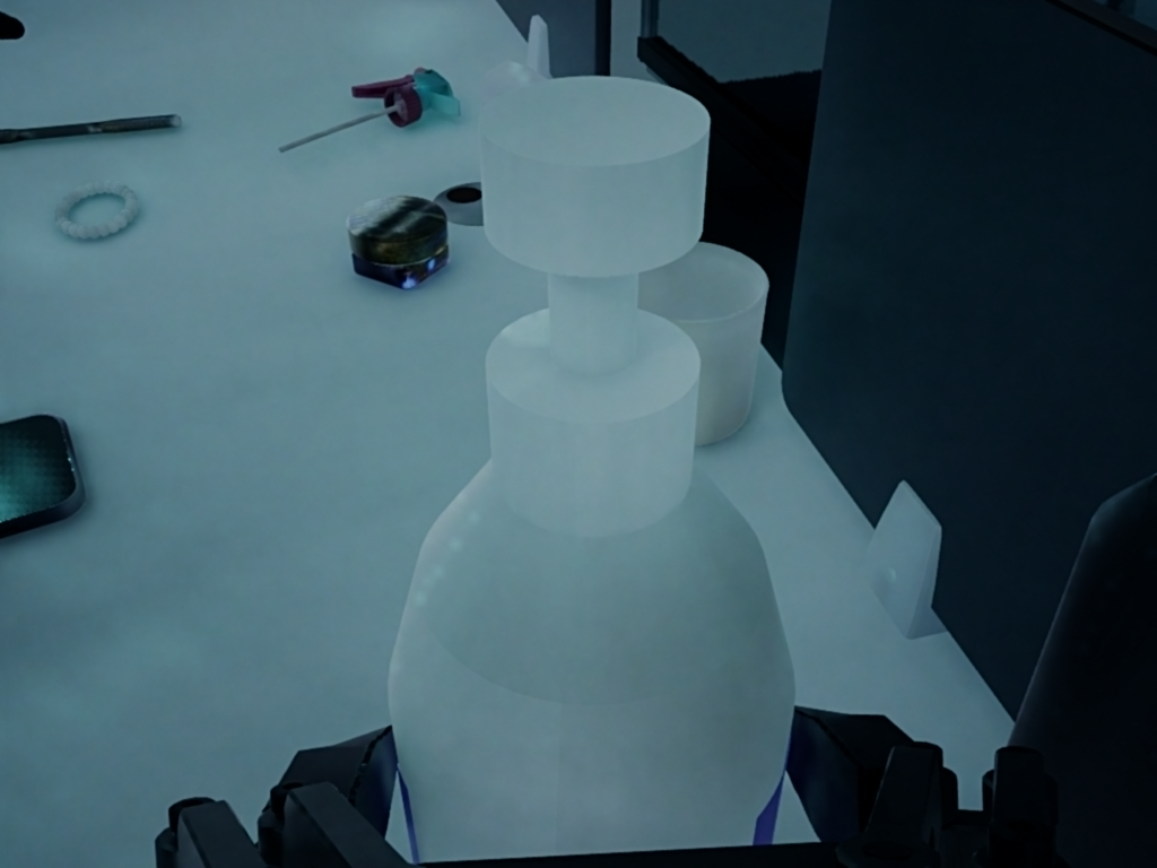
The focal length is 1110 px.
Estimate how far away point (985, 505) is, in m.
0.403
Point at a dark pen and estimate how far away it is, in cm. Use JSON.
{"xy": [109, 124], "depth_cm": 88.0}
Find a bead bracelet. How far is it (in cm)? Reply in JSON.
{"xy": [69, 225], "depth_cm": 74.6}
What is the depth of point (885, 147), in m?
0.429
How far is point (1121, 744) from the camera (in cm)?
24.2
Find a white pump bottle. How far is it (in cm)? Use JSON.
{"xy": [634, 578], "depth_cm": 15.7}
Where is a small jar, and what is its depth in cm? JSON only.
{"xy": [398, 252], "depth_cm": 67.1}
